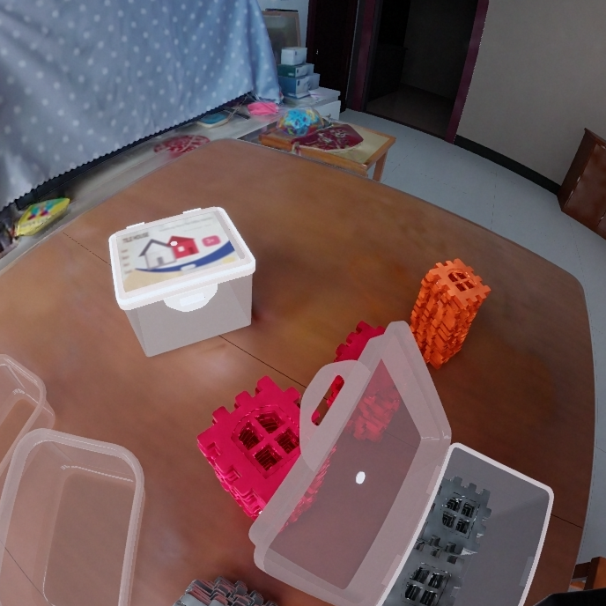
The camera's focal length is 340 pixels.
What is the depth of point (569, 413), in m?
0.281
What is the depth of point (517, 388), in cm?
30.7
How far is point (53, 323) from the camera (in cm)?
34.2
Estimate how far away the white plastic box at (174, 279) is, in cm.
29.0
